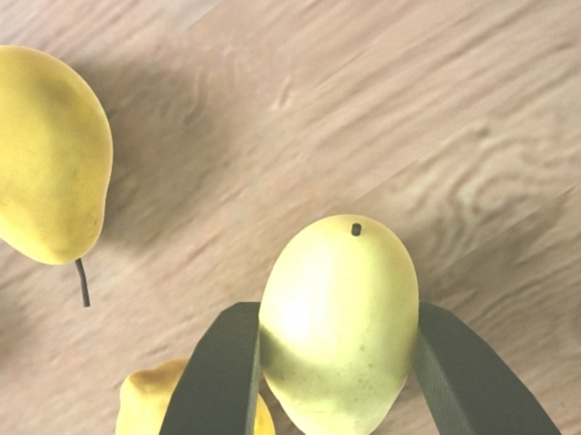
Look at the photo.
Prompt: i need the depth for the yellow fruit seen at [307, 323]
a) 24.0 centimeters
b) 17.0 centimeters
Response: b

Prompt: What depth does the camera see the surface at [577, 70] at?
a) 44.7 centimeters
b) 11.6 centimeters
c) 22.8 centimeters
Response: c

Prompt: Tell me how far into the scene the surface at [561, 214] sits, measured from the camera.
a) 13.2 centimeters
b) 7.1 centimeters
c) 24.4 centimeters
d) 45.2 centimeters
Response: c

Prompt: What's the camera's distance to the surface at [259, 99]?
a) 15.1 centimeters
b) 23.2 centimeters
Response: b

Prompt: How far is the surface at [561, 214] from the yellow fruit seen at [307, 323]?
a) 14.2 centimeters
b) 22.3 centimeters
Response: a

Prompt: The surface at [430, 70] is how far from the camera?
a) 10.4 centimeters
b) 22.8 centimeters
c) 50.1 centimeters
Response: b

Prompt: How far does the camera sit from the surface at [211, 241]?
a) 36.6 centimeters
b) 24.9 centimeters
c) 16.9 centimeters
Response: b

Prompt: Say how far the surface at [211, 241] is from the surface at [356, 163].
a) 29.5 centimeters
b) 58.7 centimeters
c) 7.4 centimeters
d) 14.8 centimeters
Response: c

